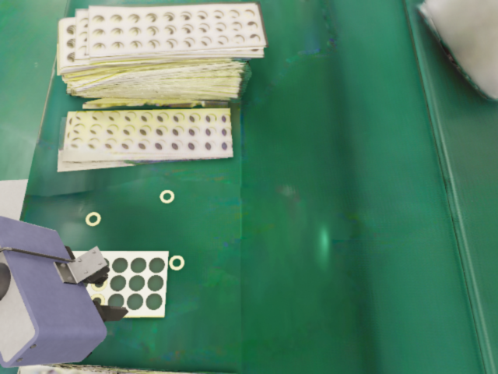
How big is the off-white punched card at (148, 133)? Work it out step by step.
Real size ≈ 29.4 cm
Edge pixels: (65, 136), (231, 131)
Apparent size = sqrt((231 - 65)^2 + (136 - 131)^2) = 166 px
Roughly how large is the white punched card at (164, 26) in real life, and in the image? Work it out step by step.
Real size ≈ 29.5 cm
Edge pixels: (87, 30), (264, 22)
Apparent size = sqrt((264 - 87)^2 + (30 - 22)^2) = 177 px
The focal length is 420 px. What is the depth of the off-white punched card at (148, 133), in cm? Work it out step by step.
Distance from the camera = focal length * real size / apparent size = 420 * 29.4 / 166 = 74.4 cm
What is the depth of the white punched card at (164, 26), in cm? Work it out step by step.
Distance from the camera = focal length * real size / apparent size = 420 * 29.5 / 177 = 70.0 cm
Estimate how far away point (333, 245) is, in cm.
71.0
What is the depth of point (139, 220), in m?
0.70
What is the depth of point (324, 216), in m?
0.73
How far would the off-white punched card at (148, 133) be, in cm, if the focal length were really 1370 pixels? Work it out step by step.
Distance from the camera = focal length * real size / apparent size = 1370 * 29.4 / 166 = 242.6 cm
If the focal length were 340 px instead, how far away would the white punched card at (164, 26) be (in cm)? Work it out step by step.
Distance from the camera = focal length * real size / apparent size = 340 * 29.5 / 177 = 56.7 cm
